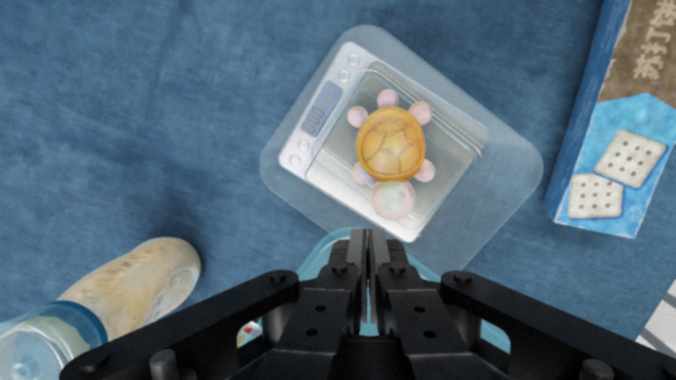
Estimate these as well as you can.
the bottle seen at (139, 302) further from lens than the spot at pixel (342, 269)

yep

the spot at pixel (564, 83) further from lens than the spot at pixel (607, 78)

yep

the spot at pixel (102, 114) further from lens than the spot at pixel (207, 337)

yep

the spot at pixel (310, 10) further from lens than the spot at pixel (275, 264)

nope

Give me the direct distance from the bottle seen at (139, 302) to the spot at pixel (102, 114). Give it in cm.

16.0

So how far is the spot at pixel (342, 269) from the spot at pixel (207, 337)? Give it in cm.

4.2

